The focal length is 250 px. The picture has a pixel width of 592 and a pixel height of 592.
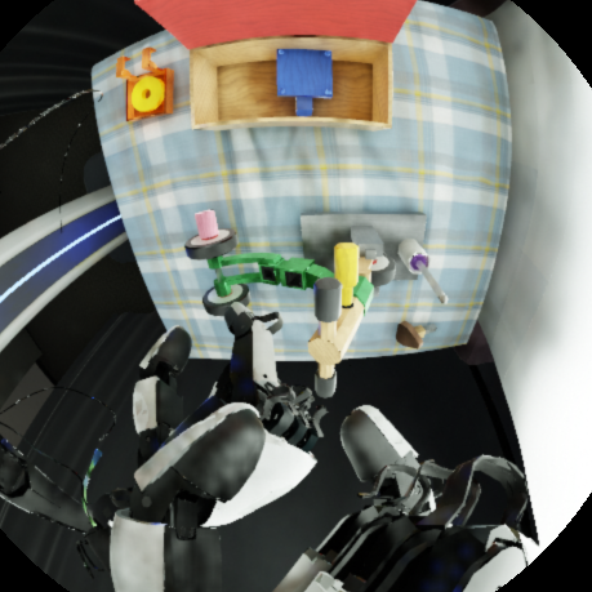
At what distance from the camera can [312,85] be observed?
16.6 centimetres

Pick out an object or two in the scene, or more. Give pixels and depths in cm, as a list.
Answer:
- basket [168,99]: 19.0 cm
- yellow stemmed cylinder [345,276]: 16.1 cm
- box [290,5]: 8.3 cm
- wheel [201,246]: 22.6 cm
- handlebar [328,314]: 13.5 cm
- seat [408,338]: 33.2 cm

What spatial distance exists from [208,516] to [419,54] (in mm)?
385

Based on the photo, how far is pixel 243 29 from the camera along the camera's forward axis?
0.107 m

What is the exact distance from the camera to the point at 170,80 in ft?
0.591

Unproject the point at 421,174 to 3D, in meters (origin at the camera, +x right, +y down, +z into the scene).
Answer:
(0.139, -0.132, 0.235)

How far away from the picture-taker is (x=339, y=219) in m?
0.262

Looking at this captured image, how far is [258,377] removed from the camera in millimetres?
128

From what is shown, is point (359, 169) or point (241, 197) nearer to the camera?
point (359, 169)

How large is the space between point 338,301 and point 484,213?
265 mm

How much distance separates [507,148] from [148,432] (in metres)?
0.449

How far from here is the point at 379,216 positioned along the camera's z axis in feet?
0.838

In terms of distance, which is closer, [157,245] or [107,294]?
[157,245]

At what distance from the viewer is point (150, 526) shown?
4.4 centimetres

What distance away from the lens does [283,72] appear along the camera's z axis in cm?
15.8

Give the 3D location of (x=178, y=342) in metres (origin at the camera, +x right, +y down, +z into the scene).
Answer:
(-0.095, 0.038, 0.189)

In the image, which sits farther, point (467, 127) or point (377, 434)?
point (467, 127)

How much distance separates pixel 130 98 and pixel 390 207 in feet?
1.081
